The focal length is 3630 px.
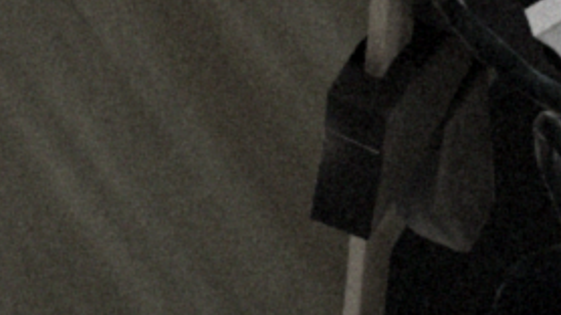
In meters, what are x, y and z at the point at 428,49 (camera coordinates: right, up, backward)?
(0.039, 0.028, -0.954)

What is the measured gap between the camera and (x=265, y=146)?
1911 millimetres

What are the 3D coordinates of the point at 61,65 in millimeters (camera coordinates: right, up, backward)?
(-117, 49, -1941)

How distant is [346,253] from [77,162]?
0.150 meters

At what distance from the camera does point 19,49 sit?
1.946 meters

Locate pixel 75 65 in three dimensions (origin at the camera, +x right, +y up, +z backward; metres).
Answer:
(-0.109, 0.049, -1.941)

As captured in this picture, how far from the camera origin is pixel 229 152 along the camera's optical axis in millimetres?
1908

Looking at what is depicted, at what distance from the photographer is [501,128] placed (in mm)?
1663

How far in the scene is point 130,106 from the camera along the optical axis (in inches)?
75.79

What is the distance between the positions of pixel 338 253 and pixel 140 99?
0.144 metres

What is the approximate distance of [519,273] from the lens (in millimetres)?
785

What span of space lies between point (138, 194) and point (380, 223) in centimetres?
89.2

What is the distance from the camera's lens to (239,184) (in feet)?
6.216

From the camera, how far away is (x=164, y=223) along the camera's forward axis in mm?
1877

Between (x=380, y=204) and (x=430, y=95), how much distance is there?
33 mm

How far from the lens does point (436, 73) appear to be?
965 millimetres

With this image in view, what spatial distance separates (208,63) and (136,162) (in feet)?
0.258
